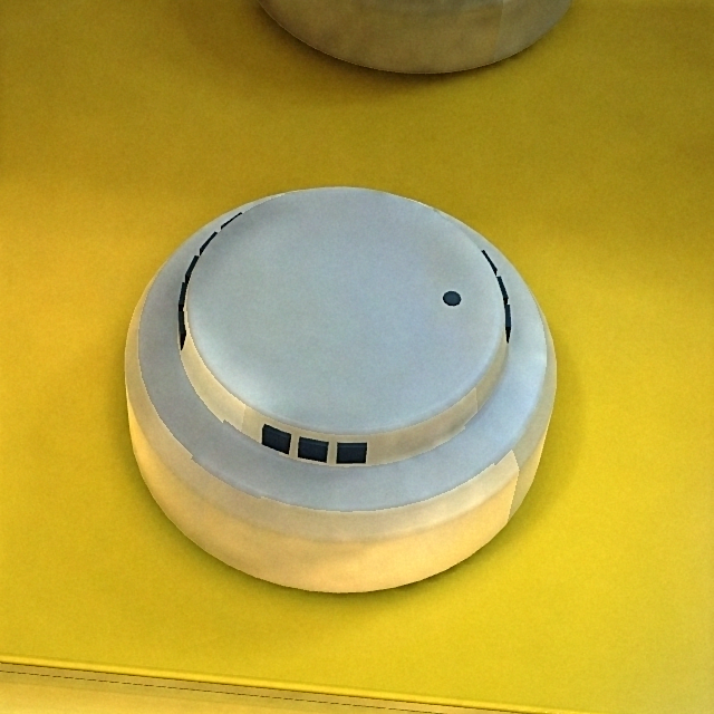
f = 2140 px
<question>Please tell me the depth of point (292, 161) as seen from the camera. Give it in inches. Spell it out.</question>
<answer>twenty-two inches</answer>
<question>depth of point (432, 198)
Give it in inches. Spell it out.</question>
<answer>twenty-one inches</answer>
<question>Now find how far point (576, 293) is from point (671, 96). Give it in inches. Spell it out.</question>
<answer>three inches</answer>
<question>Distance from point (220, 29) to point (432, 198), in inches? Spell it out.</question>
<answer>three inches</answer>
